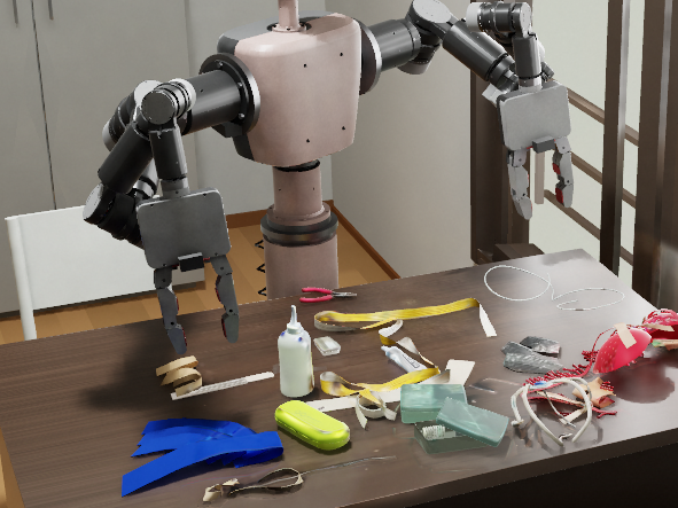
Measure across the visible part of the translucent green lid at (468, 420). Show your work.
Physical size: about 11.7 cm
Edge pixels: (439, 411), (504, 433)
Size in the image = sqrt((504 - 439)^2 + (433 - 411)^2) = 69 px
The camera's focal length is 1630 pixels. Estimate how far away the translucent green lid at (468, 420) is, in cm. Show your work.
Distance from the camera = focal length * physical size / size in the image = 1630 * 11.7 / 69 = 276.4 cm
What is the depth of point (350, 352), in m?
3.13
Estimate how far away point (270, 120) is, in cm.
323.3
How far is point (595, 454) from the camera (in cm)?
279.1
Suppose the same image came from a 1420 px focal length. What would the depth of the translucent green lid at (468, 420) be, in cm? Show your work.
Distance from the camera = focal length * physical size / size in the image = 1420 * 11.7 / 69 = 240.8 cm
